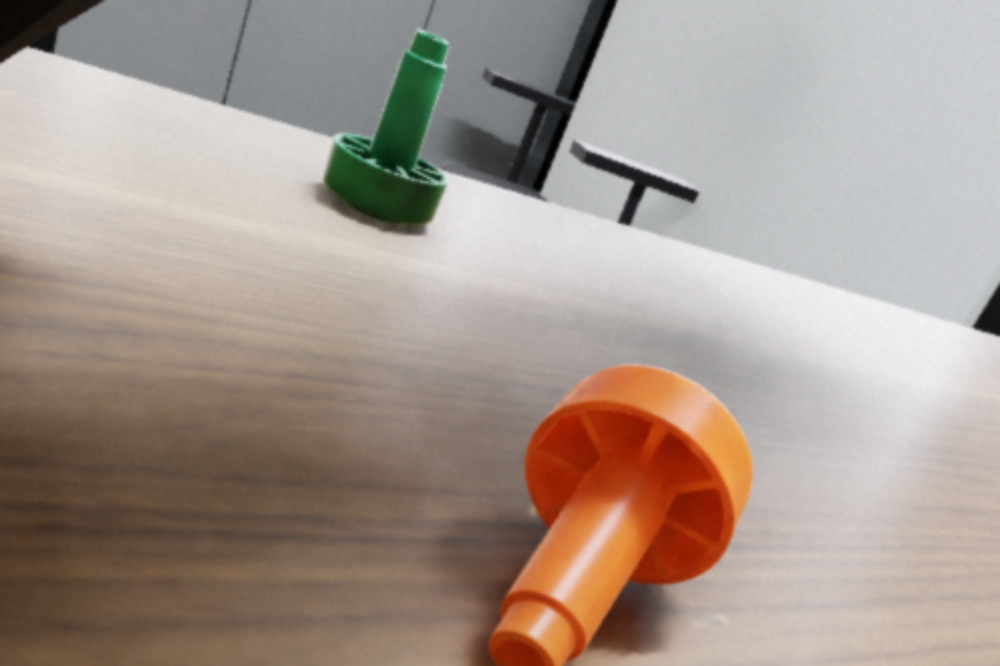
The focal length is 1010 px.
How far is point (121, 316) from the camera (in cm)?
17.2
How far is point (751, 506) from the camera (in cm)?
21.2
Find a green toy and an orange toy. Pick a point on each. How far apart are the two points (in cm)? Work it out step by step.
Green toy: at (357, 161), depth ≈ 27.1 cm
Orange toy: at (683, 469), depth ≈ 14.9 cm
Gap in the image plane ≈ 11.0 cm
Depth gap = 27.1 - 14.9 = 12.2 cm
Straight-line distance = sqrt(gap in the image plane^2 + depth gap^2) = sqrt(11.0^2 + 12.2^2) = 16.4 cm
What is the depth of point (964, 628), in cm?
20.2
